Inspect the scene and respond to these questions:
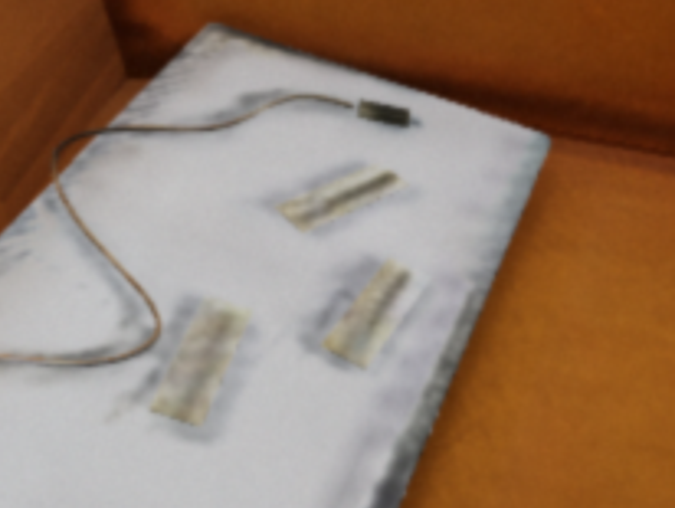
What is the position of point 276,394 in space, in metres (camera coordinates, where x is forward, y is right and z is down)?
(0.409, -0.021, 0.049)

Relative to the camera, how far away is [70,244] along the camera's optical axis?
449mm

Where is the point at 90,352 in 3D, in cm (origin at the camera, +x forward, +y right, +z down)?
(41.1, -8.7, 3.5)

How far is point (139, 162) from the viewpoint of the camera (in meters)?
0.49

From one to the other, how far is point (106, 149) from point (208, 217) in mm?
60

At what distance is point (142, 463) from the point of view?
38.0cm

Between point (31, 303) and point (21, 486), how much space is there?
0.08m

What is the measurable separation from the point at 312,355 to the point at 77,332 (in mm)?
85

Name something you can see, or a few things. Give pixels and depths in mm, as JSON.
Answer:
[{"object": "white panel", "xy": [60, 401], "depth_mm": 394}]

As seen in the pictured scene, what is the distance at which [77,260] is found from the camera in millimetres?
443

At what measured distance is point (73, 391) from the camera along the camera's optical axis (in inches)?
15.65

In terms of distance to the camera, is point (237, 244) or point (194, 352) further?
point (237, 244)

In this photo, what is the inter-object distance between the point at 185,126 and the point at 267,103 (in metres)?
0.04

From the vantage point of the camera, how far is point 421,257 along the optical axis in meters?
0.47

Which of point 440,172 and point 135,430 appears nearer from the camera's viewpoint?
point 135,430

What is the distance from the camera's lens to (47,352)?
408 mm

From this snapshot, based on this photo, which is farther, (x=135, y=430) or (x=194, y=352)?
(x=194, y=352)

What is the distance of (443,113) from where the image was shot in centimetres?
55.1
